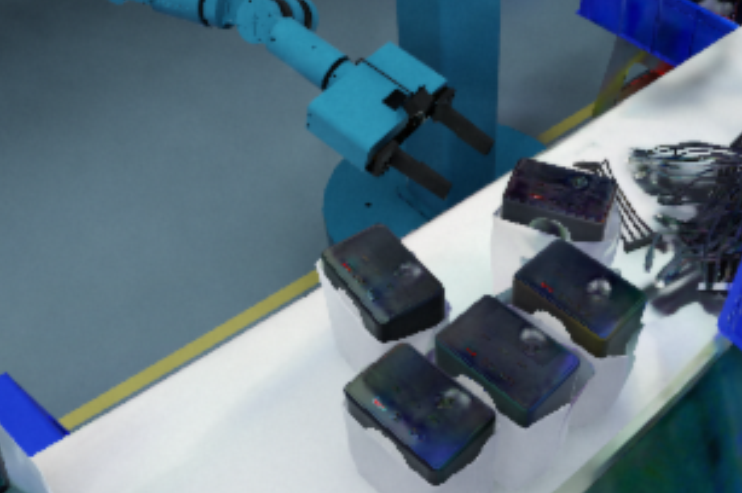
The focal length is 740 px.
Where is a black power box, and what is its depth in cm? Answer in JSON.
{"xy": [545, 204], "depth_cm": 69.2}
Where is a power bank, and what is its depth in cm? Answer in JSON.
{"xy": [559, 288], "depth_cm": 61.5}
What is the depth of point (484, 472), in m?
0.552
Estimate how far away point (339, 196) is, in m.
1.605
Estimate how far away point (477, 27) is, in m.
1.259
